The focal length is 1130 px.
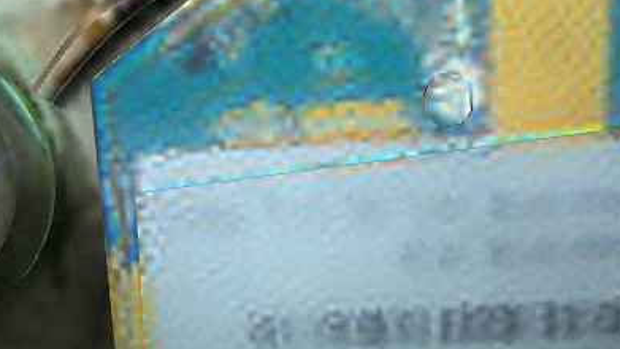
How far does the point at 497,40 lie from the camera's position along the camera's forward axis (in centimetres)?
9.3

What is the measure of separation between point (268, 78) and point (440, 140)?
0.015 m

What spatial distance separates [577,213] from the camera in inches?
3.82

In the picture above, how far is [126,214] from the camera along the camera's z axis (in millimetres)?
97

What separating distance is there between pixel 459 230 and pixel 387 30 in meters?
0.018

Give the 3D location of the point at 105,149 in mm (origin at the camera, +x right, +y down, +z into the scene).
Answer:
(-17, -2, 96)

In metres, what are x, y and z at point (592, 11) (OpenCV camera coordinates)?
(0.023, -0.013, 0.093)

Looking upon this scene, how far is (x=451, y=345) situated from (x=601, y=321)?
0.044ft

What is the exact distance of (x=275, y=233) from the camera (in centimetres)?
9.7

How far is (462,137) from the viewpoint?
3.77 inches

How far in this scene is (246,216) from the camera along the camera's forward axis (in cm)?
9.7

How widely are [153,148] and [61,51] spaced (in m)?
0.015

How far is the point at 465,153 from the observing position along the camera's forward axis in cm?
9.5

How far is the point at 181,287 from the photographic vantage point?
3.88 inches

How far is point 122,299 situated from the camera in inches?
3.92

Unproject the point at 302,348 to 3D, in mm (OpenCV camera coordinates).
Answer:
(-1, 15, 100)
